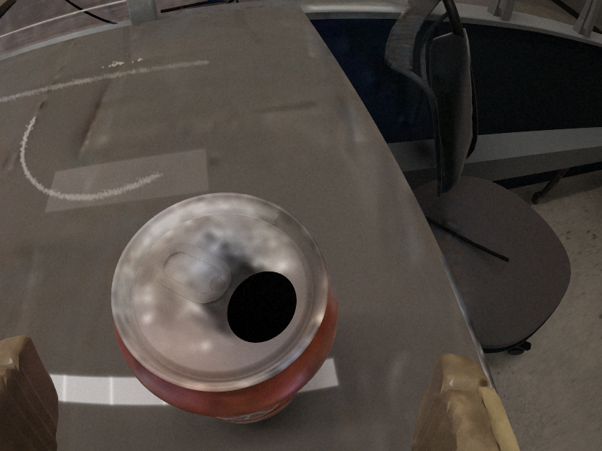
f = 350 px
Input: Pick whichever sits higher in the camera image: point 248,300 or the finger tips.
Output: point 248,300
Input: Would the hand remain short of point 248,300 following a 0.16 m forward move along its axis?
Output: no
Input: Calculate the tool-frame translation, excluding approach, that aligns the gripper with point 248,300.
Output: 0.002 m to the right and 0.027 m down
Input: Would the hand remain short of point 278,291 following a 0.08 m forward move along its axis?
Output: no
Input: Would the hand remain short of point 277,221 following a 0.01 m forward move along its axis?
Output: yes
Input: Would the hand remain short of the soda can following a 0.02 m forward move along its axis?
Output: no
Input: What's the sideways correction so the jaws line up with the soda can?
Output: 0.002 m to the right
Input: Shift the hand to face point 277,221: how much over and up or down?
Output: 0.013 m to the right and 0.037 m up
